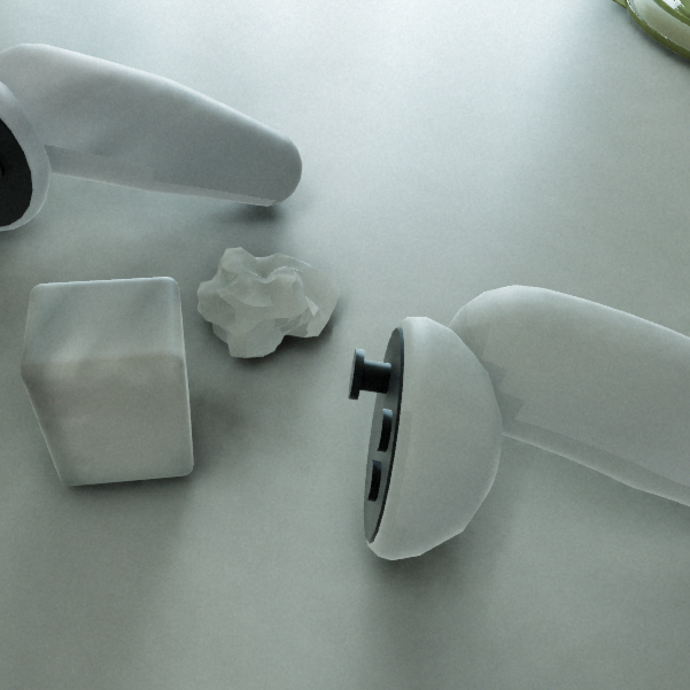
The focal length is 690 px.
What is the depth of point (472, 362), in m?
0.14
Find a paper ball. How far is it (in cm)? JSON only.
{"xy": [280, 300], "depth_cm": 20.2}
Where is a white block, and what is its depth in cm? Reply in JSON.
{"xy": [71, 378], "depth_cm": 14.5}
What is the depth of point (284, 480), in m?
0.18
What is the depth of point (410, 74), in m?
0.33
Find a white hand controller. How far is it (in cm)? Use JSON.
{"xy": [8, 147], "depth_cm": 21.0}
